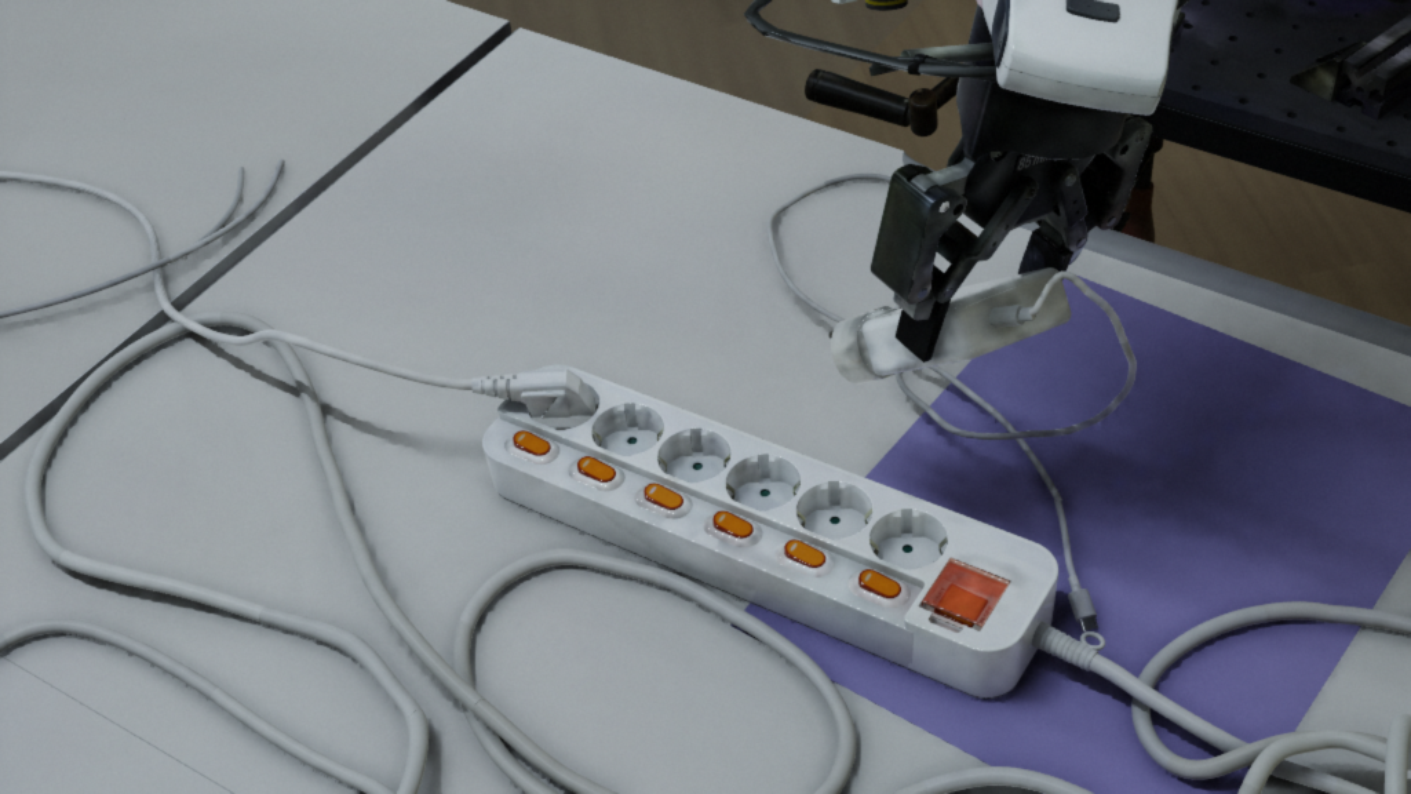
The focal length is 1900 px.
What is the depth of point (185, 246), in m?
1.223
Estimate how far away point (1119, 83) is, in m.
0.724
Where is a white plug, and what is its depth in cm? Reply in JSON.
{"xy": [567, 404], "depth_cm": 102.1}
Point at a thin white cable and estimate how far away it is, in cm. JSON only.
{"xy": [1080, 607], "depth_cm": 94.8}
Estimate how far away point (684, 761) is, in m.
0.910
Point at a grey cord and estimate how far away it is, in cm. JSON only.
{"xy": [276, 178], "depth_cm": 126.1}
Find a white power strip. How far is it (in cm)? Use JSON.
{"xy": [633, 459], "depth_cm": 99.8}
